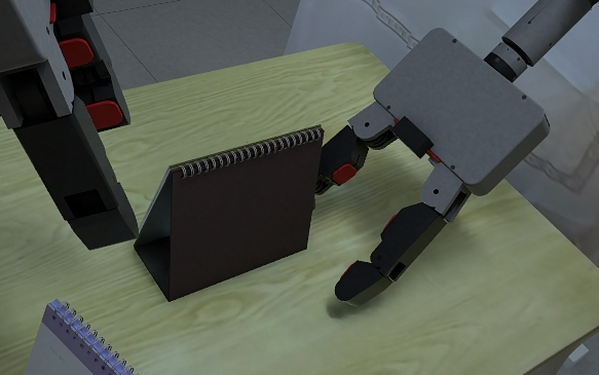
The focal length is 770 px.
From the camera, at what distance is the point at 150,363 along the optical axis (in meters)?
0.776

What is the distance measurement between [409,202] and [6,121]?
0.664m

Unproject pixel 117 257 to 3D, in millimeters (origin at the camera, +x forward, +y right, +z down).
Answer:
(858, -203, 78)

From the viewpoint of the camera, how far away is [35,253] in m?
0.833

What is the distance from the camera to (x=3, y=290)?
2.594 ft

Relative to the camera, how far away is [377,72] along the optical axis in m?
1.254

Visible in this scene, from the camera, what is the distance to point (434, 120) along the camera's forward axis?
0.863 metres

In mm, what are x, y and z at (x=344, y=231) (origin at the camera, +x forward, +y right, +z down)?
(979, 57, 56)

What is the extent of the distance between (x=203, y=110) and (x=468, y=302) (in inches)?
17.33

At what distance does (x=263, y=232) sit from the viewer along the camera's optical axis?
34.36 inches

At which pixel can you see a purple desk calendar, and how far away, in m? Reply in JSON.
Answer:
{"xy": [57, 361], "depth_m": 0.616}

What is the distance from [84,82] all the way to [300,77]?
1.908 feet

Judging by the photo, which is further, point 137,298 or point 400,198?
point 400,198

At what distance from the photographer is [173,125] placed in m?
1.035

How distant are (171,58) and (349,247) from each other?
155.0 centimetres

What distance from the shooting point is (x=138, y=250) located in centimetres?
86.9

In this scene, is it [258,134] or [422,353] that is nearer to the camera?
[422,353]

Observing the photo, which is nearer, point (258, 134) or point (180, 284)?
point (180, 284)
